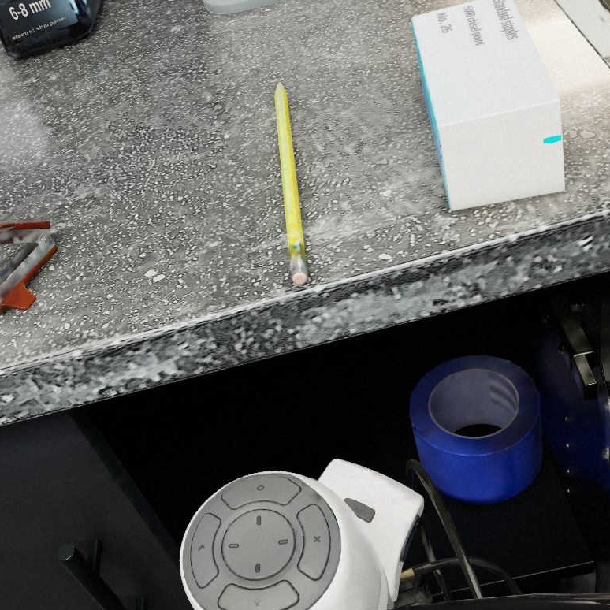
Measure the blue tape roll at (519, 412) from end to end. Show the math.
Actual span ≈ 13.1 cm
Edges: (472, 355), (478, 505)
Span in pixels = √((478 - 472)² + (505 - 355)²) = 150 px
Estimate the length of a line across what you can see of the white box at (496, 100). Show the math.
Actual span ≈ 5.8 cm
Edges: (428, 116), (554, 87)
Span in pixels = √((554 - 428)² + (116 - 87)²) = 129 px
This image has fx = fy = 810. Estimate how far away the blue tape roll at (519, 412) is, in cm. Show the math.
Distance = focal length · actual span / span in pixels = 810 · 13.1 / 150 = 70.7 cm
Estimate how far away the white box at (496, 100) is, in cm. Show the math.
Distance = focal length · actual span / span in pixels = 810 · 5.8 / 129 = 36.4 cm
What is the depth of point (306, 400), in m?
0.845
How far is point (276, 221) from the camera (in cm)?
41.6
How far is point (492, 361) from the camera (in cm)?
71.3
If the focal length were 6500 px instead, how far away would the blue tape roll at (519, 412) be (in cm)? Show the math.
Distance = focal length · actual span / span in pixels = 6500 · 13.1 / 150 = 567.7 cm
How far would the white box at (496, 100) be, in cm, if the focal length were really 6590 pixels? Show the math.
Distance = focal length · actual span / span in pixels = 6590 · 5.8 / 129 = 296.3 cm
